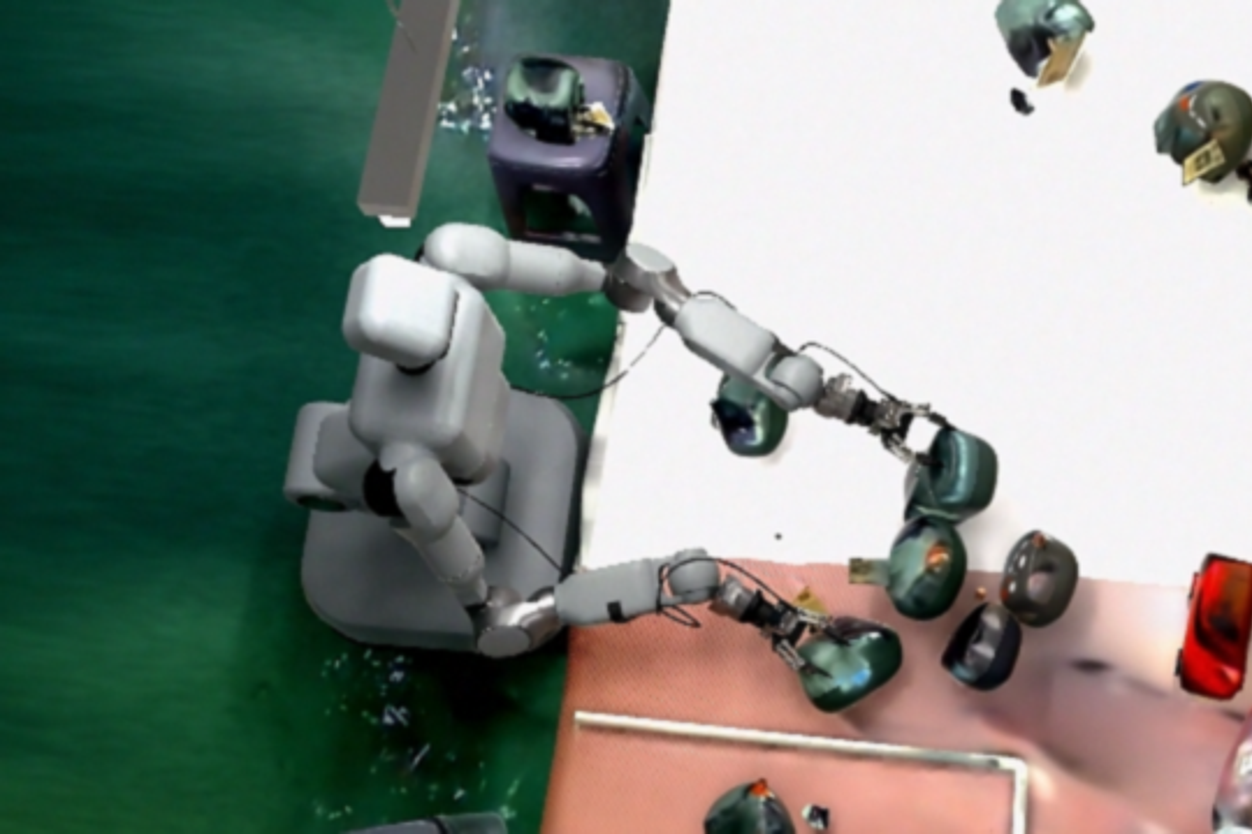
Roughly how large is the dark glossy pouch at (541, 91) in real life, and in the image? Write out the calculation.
Actual size ≈ 21.5 cm
Edges: (518, 60), (577, 140)
Size in pixels = √((577 - 518)² + (140 - 60)²) = 99 px
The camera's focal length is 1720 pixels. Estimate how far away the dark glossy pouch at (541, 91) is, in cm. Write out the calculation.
Depth = focal length · actual size / size in pixels = 1720 · 21.5 / 99 = 373.5 cm
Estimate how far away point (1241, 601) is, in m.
2.984
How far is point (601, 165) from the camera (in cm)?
378.7
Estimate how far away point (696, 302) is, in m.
3.094
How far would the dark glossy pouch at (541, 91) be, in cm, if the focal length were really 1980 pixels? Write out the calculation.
Depth = focal length · actual size / size in pixels = 1980 · 21.5 / 99 = 430.0 cm
